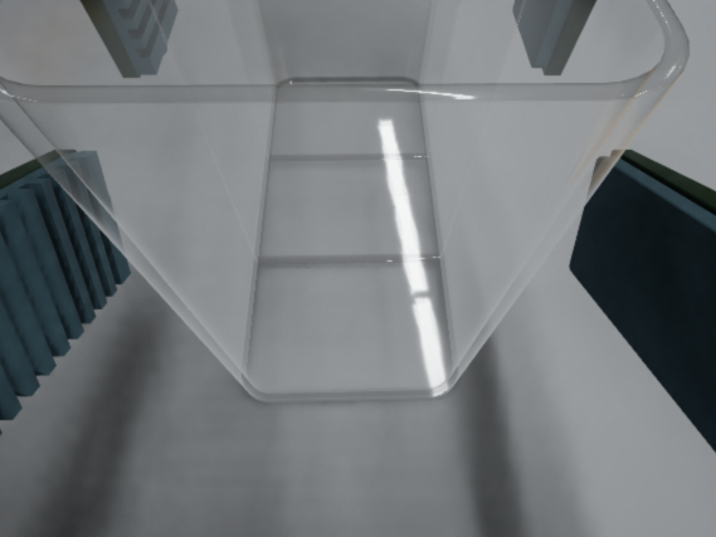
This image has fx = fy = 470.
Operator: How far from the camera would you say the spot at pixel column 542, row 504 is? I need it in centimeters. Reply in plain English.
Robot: The camera sees the spot at pixel column 542, row 504 at a depth of 11.0 cm.
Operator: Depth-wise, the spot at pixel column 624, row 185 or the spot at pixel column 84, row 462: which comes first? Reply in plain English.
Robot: Of the spot at pixel column 624, row 185 and the spot at pixel column 84, row 462, the lower depth value goes to the spot at pixel column 624, row 185.
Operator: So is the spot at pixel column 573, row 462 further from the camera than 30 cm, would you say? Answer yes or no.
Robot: No
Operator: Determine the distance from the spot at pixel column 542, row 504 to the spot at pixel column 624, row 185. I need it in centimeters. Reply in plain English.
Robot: The estimated distance from the spot at pixel column 624, row 185 to the spot at pixel column 542, row 504 is 7.9 cm.
